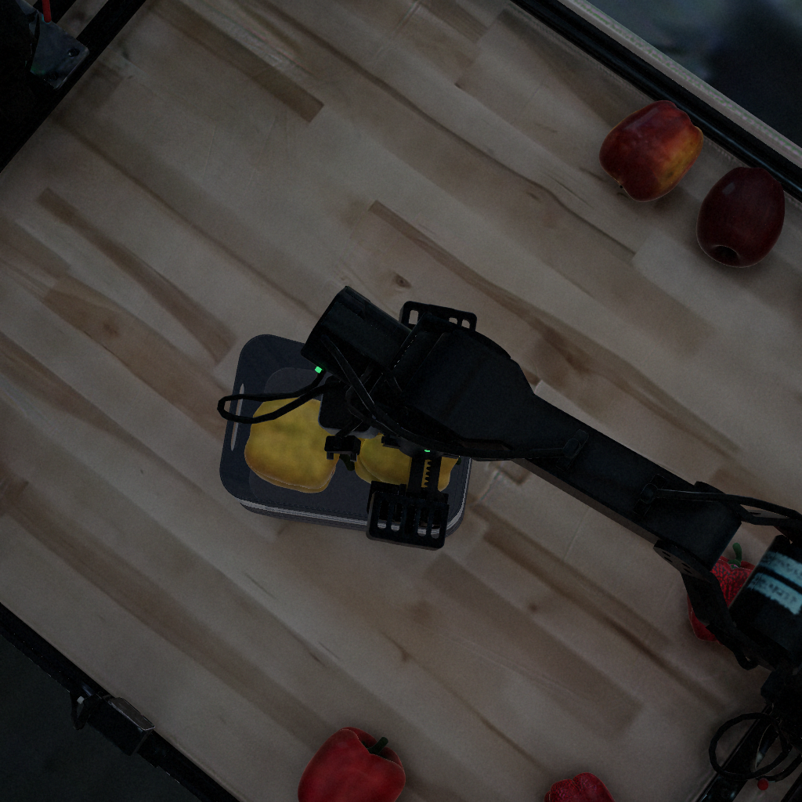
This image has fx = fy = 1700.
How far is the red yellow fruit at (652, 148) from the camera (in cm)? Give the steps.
Actual size ≈ 8.4 cm
Edge pixels: (618, 183), (687, 114)
Size in the image = √((687 - 618)² + (183 - 114)²) = 98 px
Depth = focal length × actual size / size in the image = 1700 × 8.4 / 98 = 145.7 cm
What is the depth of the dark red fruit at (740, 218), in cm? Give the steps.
Actual size ≈ 8.9 cm
Edge pixels: (719, 262), (765, 169)
Size in the image = √((765 - 719)² + (262 - 169)²) = 104 px
Depth = focal length × actual size / size in the image = 1700 × 8.9 / 104 = 145.5 cm
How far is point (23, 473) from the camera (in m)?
1.522
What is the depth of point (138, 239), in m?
1.562
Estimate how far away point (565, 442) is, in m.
1.071
